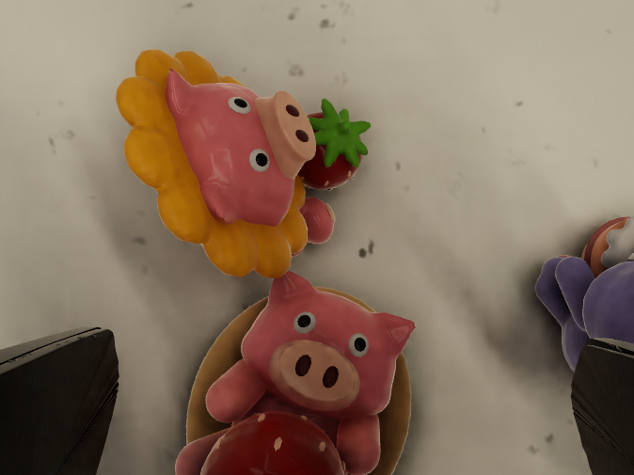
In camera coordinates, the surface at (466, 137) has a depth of 0.209 m.
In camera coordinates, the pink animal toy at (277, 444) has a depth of 0.139 m.
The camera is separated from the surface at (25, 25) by 0.212 m.
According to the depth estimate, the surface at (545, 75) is 0.214 m from the camera.
